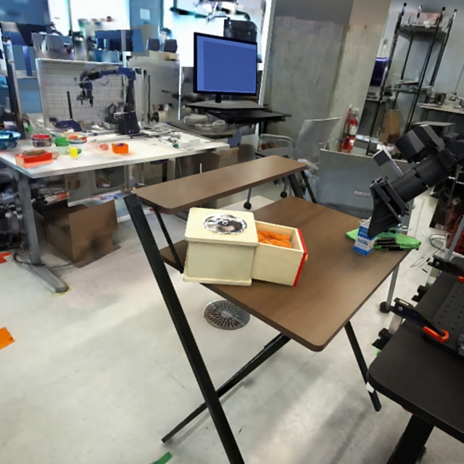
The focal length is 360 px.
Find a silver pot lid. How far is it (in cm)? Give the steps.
Pixel: (239, 225)
Opposite edges: (202, 224), (246, 224)
Span in pixels = 246 - 202 = 44 px
Real span ~ 9.7 cm
Depth = focal length * real span / span in pixels = 360 * 9.7 / 44 = 79.4 cm
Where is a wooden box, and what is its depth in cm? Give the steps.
Pixel: (247, 258)
Opposite edges: (188, 244), (306, 251)
Span in pixels = sqrt((306 - 188)**2 + (251 - 244)**2) = 118 px
Real span ~ 24.6 cm
Depth = focal length * real span / span in pixels = 360 * 24.6 / 118 = 75.1 cm
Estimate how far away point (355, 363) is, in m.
1.572
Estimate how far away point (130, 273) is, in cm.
201.0
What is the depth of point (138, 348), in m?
1.531
